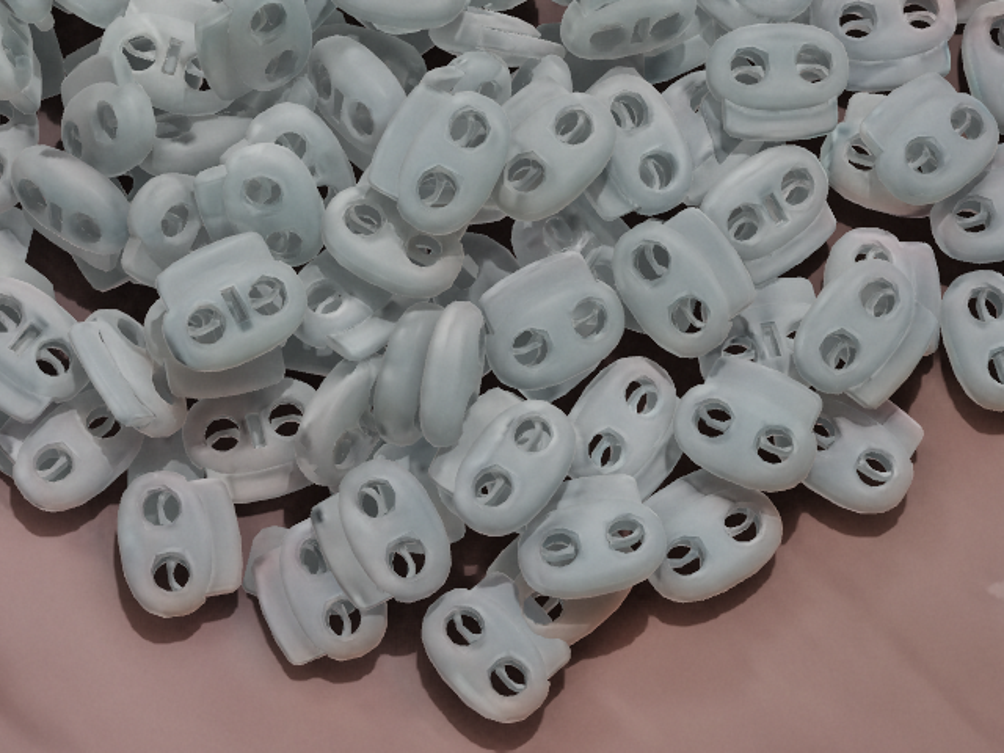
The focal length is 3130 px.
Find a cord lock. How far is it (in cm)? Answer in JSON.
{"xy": [347, 538], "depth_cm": 46.5}
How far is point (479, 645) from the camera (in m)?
0.464
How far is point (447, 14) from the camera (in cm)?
46.8
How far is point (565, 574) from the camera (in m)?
0.460
